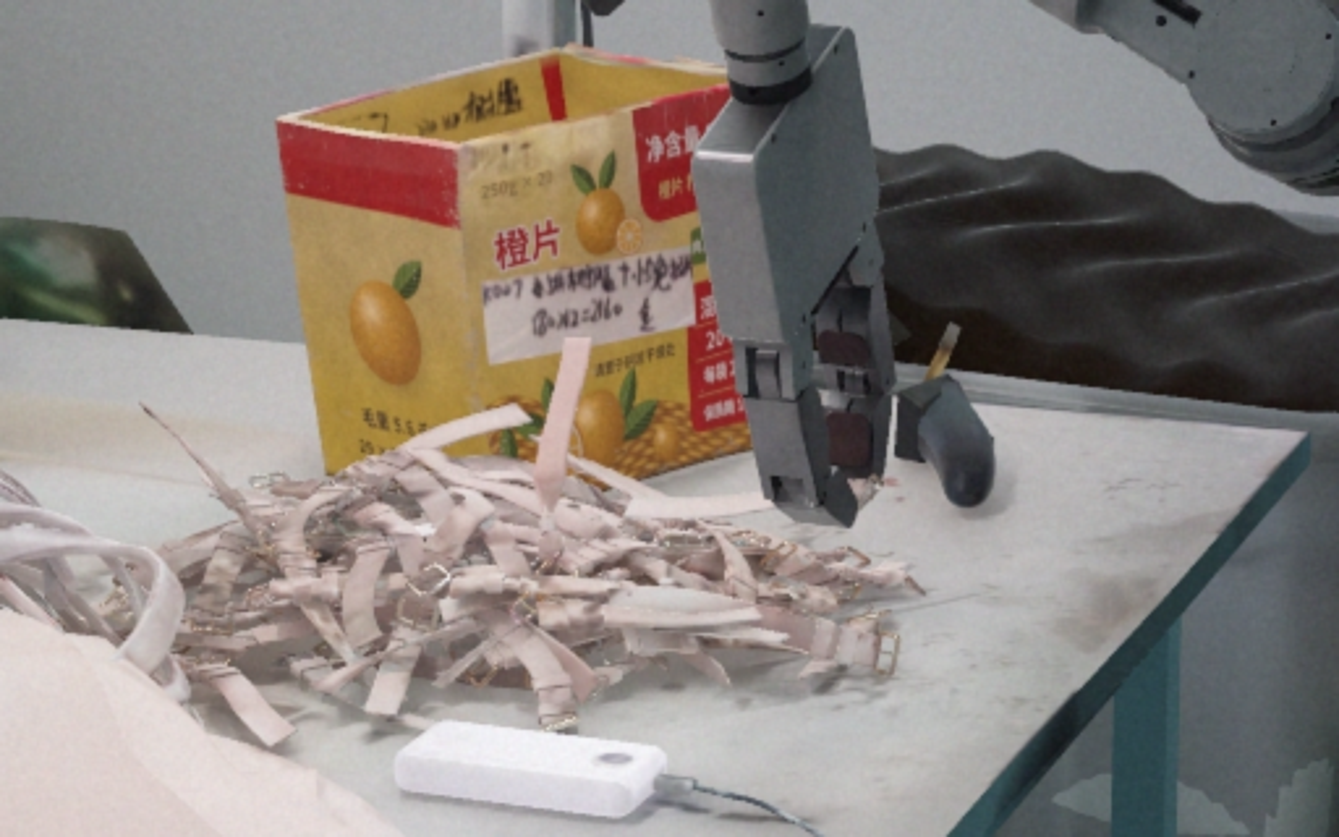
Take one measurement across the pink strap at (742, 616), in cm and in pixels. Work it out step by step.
Actual size ≈ 17.7 cm
Edge pixels: (621, 585), (898, 656)
Apparent size = √((898 - 621)² + (656 - 585)²) = 286 px
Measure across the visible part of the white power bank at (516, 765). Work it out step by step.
Actual size ≈ 17.4 cm
Edge pixels: (397, 751), (692, 788)
Apparent size = √((692 - 397)² + (788 - 751)²) = 297 px
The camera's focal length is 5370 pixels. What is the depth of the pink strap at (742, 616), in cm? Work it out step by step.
Distance = focal length · actual size / apparent size = 5370 · 17.7 / 286 = 332.3 cm
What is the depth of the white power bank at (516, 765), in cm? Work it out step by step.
Distance = focal length · actual size / apparent size = 5370 · 17.4 / 297 = 314.6 cm
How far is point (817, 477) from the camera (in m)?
3.068
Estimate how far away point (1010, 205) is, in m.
4.889
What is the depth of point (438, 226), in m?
3.624
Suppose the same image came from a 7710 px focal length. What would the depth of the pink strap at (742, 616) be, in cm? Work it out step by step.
Distance = focal length · actual size / apparent size = 7710 · 17.7 / 286 = 477.2 cm
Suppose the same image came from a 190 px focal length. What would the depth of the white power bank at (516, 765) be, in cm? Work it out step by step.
Distance = focal length · actual size / apparent size = 190 · 17.4 / 297 = 11.1 cm
